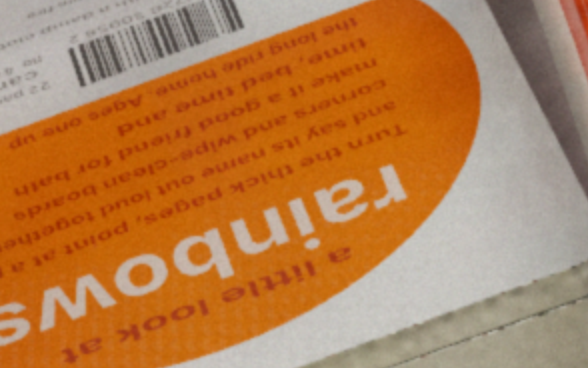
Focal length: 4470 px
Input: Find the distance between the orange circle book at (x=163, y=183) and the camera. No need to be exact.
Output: 21 inches.
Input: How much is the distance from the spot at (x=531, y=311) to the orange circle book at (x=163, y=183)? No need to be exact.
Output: The distance is about 2 inches.
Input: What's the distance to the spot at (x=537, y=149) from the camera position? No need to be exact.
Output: 20 inches.
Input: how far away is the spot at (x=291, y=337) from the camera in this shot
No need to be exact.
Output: I'd say 19 inches.
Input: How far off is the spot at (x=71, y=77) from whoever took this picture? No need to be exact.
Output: Its depth is about 22 inches.
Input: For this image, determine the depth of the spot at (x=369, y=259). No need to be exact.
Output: Approximately 20 inches.
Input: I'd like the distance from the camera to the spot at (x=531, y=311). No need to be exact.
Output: I'd estimate 19 inches.
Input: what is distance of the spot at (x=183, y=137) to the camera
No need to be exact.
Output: Looks like 21 inches.
